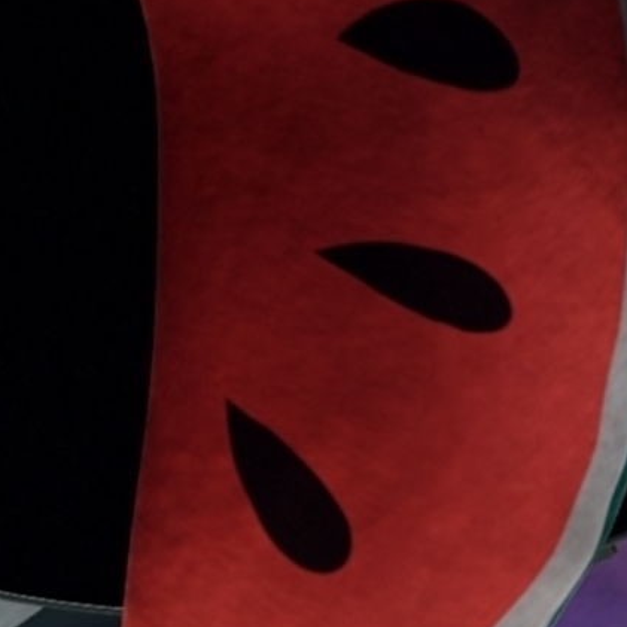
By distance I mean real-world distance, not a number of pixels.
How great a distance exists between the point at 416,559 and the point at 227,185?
0.035m

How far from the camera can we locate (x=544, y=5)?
0.130 metres

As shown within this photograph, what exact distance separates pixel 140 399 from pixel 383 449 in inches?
2.25

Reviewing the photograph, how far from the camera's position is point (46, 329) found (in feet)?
0.597

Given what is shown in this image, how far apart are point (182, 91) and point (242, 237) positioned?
0.015m

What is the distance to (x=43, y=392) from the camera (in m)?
0.177

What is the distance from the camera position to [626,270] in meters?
0.134

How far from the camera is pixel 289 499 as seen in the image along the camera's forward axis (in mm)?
132

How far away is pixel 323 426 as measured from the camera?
5.13 inches

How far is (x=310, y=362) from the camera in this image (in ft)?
0.427

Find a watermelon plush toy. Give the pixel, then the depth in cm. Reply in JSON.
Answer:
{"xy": [359, 341], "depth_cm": 12.9}

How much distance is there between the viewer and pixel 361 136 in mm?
129

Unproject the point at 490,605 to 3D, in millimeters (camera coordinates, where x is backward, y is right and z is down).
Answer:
(-134, 15, 25)

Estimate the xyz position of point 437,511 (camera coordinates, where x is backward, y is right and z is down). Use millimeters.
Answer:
(-131, 10, 16)
